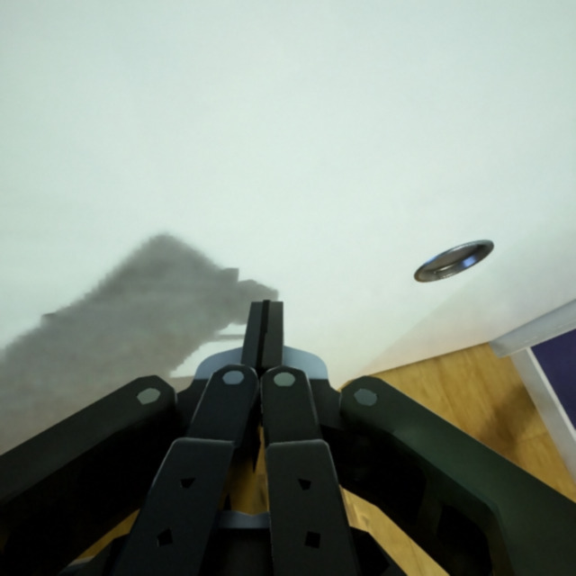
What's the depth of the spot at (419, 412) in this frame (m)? The spot at (419, 412) sits about 0.080 meters away.
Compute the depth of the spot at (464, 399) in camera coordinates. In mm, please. About 1185 millimeters.
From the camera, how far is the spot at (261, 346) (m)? 0.105 meters or so.
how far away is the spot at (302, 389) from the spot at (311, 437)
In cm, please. 1.4 centimeters or so.
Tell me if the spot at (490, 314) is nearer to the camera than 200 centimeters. yes
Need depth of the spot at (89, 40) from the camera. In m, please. Estimated at 0.085 meters.
